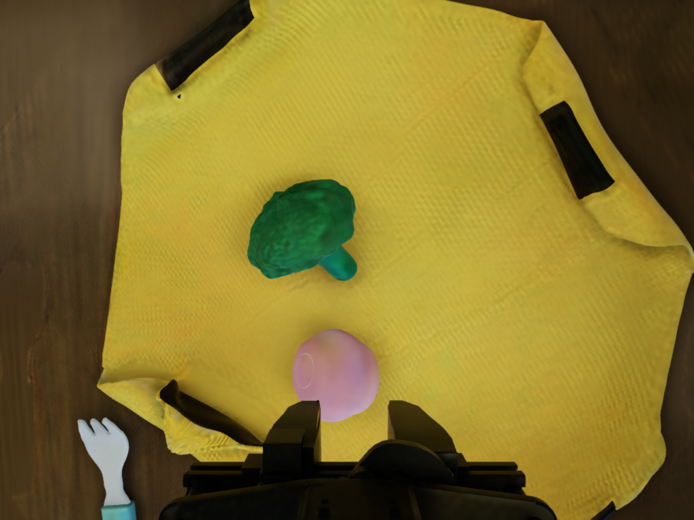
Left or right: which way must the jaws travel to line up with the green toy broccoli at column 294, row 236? The answer is left.
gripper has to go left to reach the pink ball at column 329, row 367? Yep.
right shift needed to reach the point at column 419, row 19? Yep.
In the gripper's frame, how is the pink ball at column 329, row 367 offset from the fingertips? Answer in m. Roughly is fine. Shift 0.01 metres left, 0.02 metres up and 0.03 metres forward.
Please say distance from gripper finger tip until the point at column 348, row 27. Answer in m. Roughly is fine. Looks like 0.20 metres.
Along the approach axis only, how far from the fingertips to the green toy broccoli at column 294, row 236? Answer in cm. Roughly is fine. Approx. 2 centimetres.
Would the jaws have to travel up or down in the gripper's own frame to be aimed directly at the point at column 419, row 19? To aim directly at the point at column 419, row 19, the end effector must shift, in its own frame, up.
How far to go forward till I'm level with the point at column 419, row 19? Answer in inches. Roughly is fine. 3 inches ahead.
